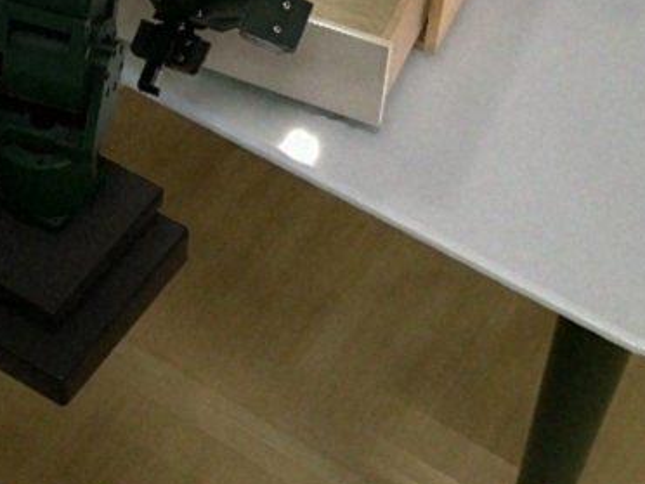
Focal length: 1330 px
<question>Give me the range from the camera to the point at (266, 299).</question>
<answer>6.4 feet</answer>
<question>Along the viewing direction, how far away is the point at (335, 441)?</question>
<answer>5.9 feet</answer>
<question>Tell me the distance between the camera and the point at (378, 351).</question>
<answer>6.2 feet</answer>
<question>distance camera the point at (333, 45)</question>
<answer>3.5 feet</answer>
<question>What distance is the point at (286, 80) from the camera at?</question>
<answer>3.7 feet</answer>
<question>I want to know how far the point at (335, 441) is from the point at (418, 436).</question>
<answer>0.4 feet</answer>
